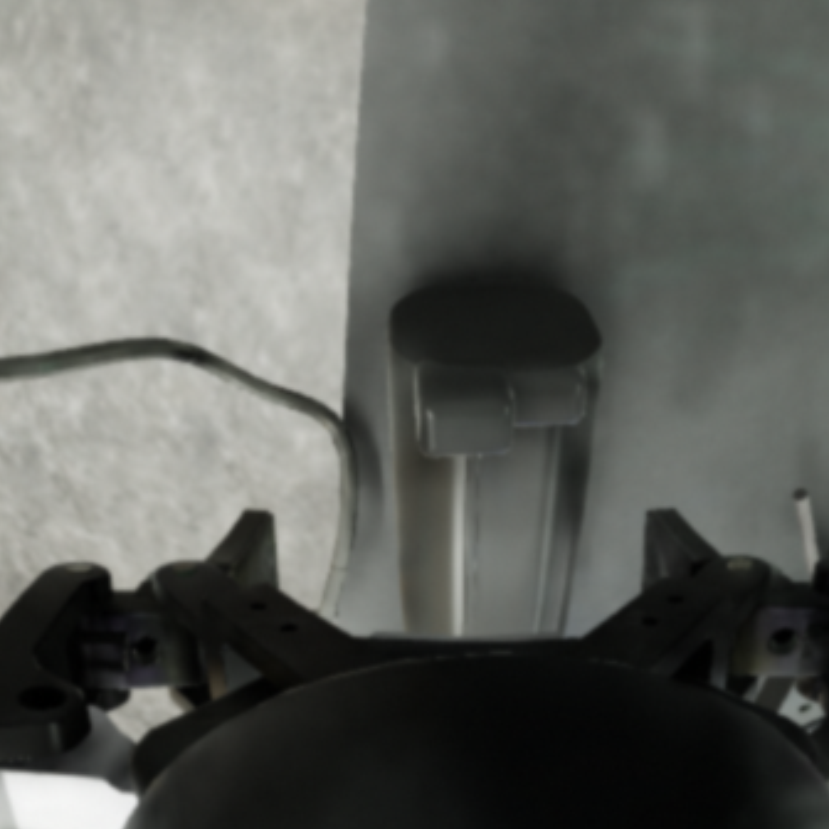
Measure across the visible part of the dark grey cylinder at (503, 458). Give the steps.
True size ≈ 4.4 cm
Edge pixels: (392, 458), (592, 458)
Size in pixels = 592 − 392 = 200 px
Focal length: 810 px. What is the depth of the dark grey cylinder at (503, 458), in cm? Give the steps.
Depth = focal length × true size / size in pixels = 810 × 4.4 / 200 = 17.8 cm
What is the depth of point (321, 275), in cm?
105.8
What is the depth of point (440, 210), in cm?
18.9
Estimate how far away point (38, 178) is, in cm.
96.2
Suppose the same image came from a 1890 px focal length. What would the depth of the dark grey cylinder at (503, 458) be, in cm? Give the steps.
Depth = focal length × true size / size in pixels = 1890 × 4.4 / 200 = 41.6 cm
